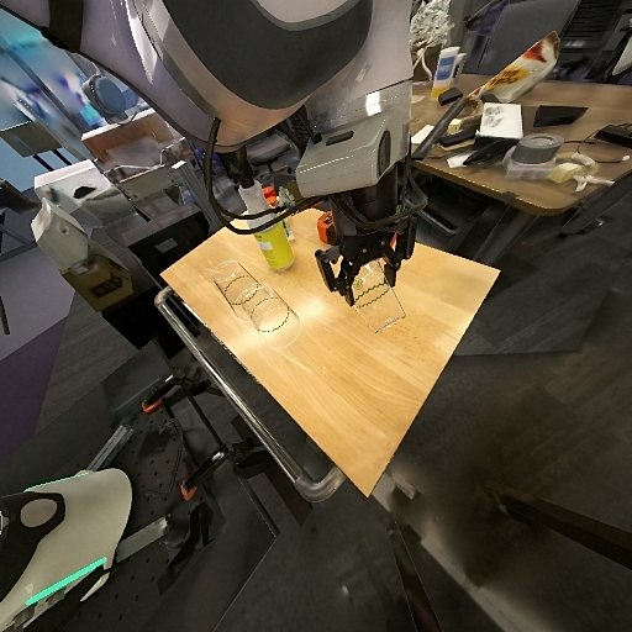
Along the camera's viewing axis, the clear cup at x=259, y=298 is 11.8 inches out.
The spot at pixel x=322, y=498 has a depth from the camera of 10.5 inches.
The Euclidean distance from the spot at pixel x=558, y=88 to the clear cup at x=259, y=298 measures 82.2 inches.
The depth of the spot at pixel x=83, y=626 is 10.9 inches.
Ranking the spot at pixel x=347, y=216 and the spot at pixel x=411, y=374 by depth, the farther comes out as the spot at pixel x=411, y=374.
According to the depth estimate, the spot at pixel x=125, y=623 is 10.7 inches from the camera.
